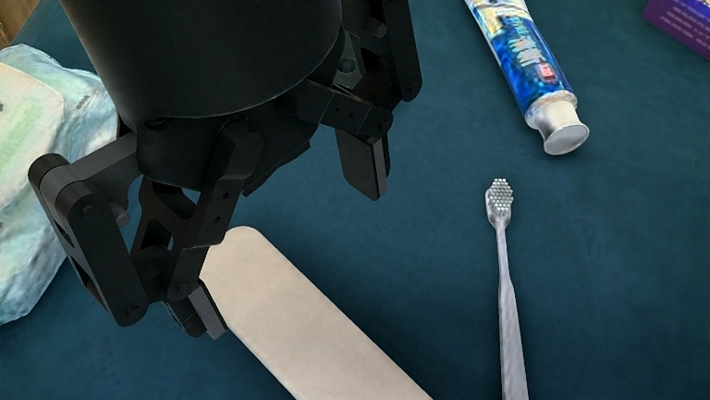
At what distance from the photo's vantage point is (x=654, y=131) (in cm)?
49.3

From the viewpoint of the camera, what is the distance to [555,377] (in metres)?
0.397

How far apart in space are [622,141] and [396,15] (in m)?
0.302

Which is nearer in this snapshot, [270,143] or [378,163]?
[270,143]

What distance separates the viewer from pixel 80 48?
0.515m

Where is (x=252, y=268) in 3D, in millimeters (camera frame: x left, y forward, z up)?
(59, 397, -40)

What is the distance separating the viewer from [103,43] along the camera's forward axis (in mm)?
170

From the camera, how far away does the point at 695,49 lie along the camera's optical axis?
533 mm

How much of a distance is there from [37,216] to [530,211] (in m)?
0.308

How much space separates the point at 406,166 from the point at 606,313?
0.160 meters

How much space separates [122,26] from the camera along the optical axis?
16.1 centimetres

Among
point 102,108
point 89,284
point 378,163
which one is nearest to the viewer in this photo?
point 89,284

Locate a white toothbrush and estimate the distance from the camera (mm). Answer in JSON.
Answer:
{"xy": [518, 376], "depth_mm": 389}

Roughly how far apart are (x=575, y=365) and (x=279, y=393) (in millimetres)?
174

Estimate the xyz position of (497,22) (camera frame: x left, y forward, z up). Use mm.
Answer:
(-107, 512, 133)

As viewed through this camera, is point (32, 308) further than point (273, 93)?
Yes

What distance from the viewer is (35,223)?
398 millimetres

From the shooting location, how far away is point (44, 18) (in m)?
0.529
